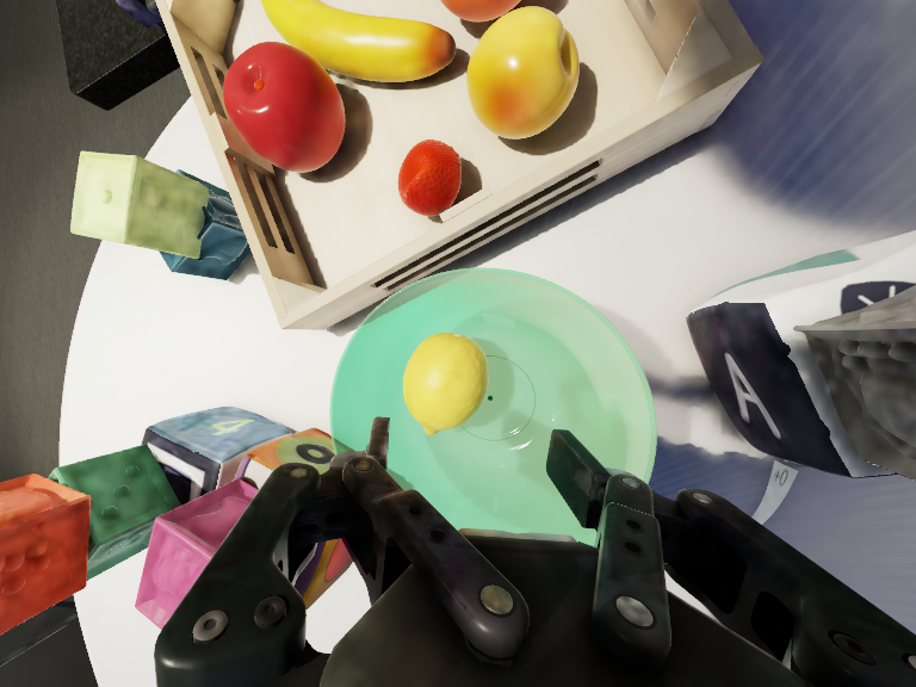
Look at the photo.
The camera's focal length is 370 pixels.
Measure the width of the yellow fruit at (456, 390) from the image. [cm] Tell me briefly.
About 5.3 centimeters.

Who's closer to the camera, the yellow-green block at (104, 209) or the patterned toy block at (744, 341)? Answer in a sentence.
The closer one is the patterned toy block.

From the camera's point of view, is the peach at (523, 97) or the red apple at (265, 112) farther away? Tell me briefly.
Farther: the red apple

